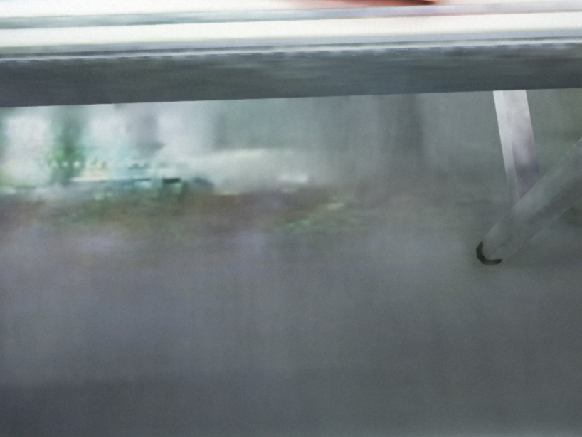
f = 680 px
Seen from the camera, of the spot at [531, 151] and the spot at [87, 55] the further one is the spot at [531, 151].
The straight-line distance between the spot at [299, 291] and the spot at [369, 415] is 0.236 m.
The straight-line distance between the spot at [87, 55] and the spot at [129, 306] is 0.765 m.
